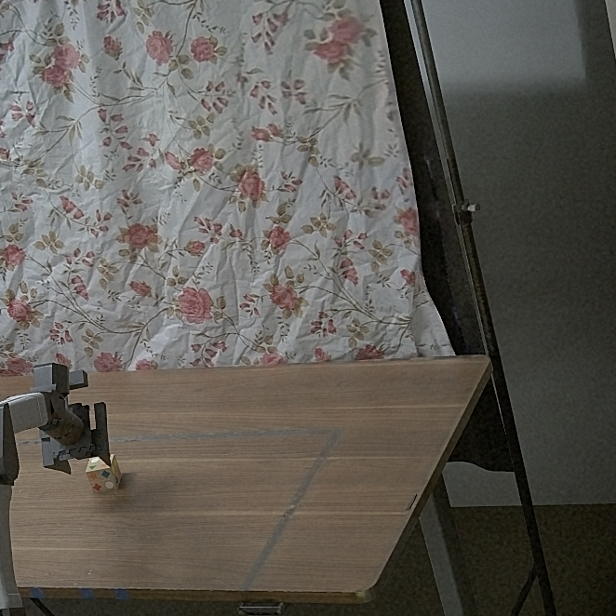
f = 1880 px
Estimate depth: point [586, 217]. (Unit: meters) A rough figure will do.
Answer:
4.3 m
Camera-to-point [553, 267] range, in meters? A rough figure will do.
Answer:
4.4 m
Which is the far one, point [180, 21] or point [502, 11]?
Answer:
Point [502, 11]
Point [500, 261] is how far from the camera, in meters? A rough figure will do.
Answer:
4.4 m
